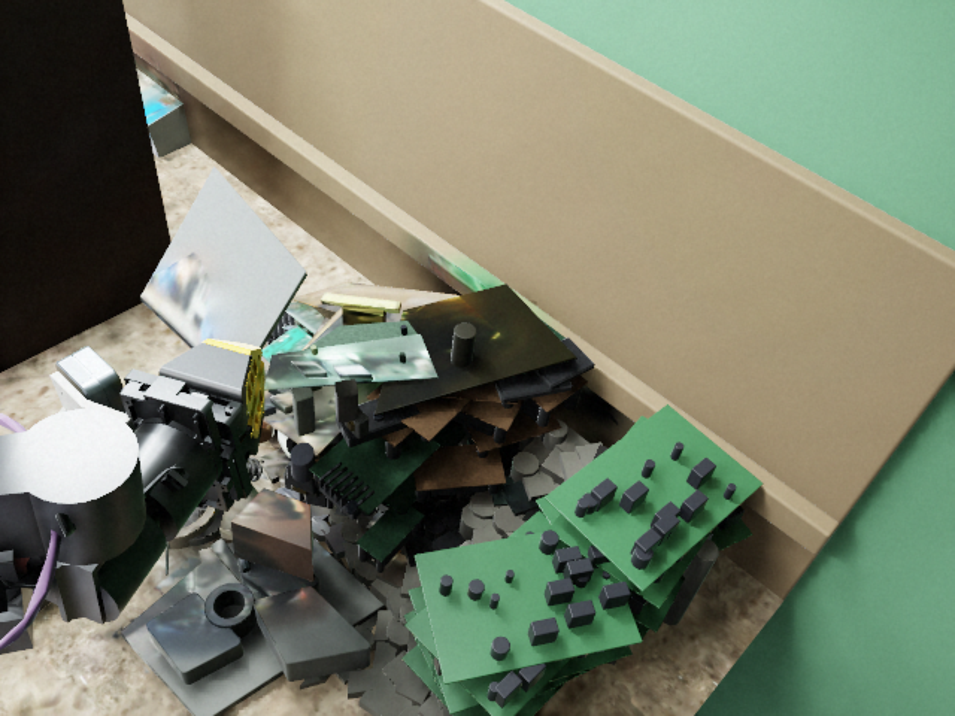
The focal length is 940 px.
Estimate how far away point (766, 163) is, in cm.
66.7
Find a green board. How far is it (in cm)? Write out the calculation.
Pixel: (366, 361)
Opposite edges: (270, 360), (426, 349)
Apparent span = √((426 − 270)² + (360 − 349)²) = 156 px
True span ≈ 14.0 cm
Distance from the camera = focal length × true span / apparent span = 940 × 14.0 / 156 = 84.4 cm
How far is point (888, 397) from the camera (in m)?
0.699
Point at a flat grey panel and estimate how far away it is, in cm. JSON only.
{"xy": [206, 255], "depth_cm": 72.4}
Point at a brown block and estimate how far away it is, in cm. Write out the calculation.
Pixel: (260, 528)
Opposite edges: (234, 517), (313, 543)
Apparent span = √((313 − 234)² + (543 − 517)²) = 83 px
True span ≈ 7.1 cm
Distance from the camera = focal length × true span / apparent span = 940 × 7.1 / 83 = 80.4 cm
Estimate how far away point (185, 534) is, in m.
0.870
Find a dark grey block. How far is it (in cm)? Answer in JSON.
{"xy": [214, 645], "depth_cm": 79.1}
